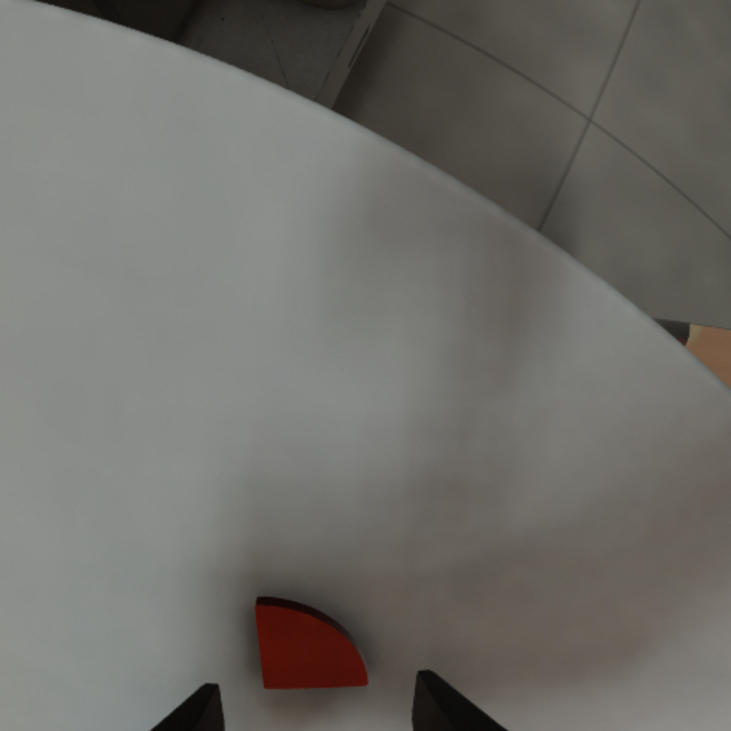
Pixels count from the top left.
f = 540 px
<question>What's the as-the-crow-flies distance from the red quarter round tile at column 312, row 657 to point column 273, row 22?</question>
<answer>Around 646 millimetres.</answer>
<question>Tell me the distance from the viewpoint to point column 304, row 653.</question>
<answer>About 107 millimetres from the camera.</answer>
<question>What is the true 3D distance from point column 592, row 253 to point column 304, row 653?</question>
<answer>Roughly 901 millimetres in a straight line.</answer>
